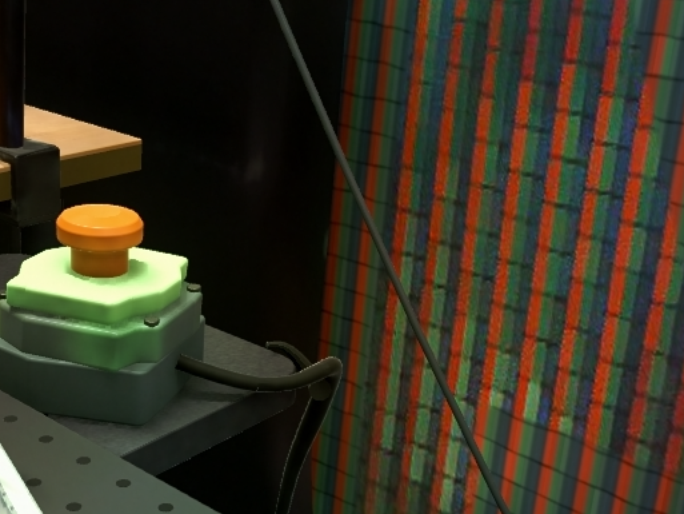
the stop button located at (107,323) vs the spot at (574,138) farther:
spot at (574,138)
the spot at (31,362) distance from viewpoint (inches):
21.1
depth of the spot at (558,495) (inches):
43.8
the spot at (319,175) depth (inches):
43.8
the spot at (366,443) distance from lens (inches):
49.1
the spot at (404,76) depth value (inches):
44.3
